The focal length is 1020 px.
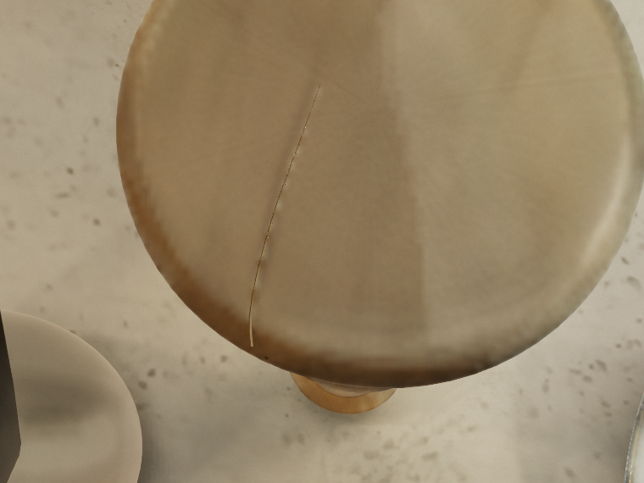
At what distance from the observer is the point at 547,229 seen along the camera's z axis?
0.084 m

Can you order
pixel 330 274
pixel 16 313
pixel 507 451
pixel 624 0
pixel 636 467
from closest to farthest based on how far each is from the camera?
pixel 330 274 < pixel 636 467 < pixel 16 313 < pixel 507 451 < pixel 624 0

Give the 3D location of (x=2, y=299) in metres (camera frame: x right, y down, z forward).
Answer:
(-0.114, 0.021, 0.367)

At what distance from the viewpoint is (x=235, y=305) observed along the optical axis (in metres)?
0.083

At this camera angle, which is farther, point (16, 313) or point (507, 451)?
point (507, 451)

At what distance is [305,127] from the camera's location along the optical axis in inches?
3.35

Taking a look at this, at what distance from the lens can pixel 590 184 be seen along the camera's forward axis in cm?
8.4

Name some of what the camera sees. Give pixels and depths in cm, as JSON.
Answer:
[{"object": "wooden pounder", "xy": [403, 246], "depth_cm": 8.3}]

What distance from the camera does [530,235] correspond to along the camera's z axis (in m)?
0.083

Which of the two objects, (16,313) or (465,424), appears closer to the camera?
(16,313)

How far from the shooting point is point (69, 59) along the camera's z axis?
0.384 m

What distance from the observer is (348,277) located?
83 millimetres

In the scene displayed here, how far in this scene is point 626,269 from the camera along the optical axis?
36.4 centimetres

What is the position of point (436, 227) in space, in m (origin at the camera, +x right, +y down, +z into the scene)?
(0.009, -0.001, 0.083)

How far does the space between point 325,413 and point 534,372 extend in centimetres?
7.5
